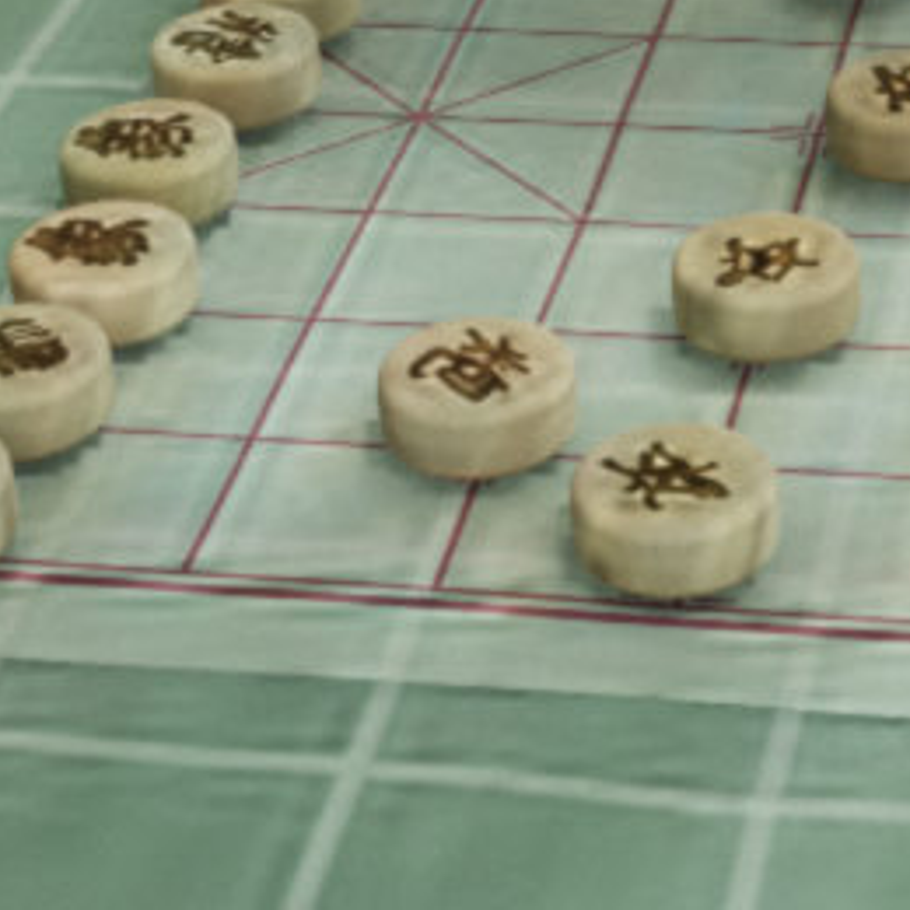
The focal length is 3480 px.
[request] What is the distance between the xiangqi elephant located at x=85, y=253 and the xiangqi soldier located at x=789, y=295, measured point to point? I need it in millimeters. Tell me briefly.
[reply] Estimated: 96 mm.
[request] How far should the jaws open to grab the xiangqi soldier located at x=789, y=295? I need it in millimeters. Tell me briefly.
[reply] Roughly 25 mm.
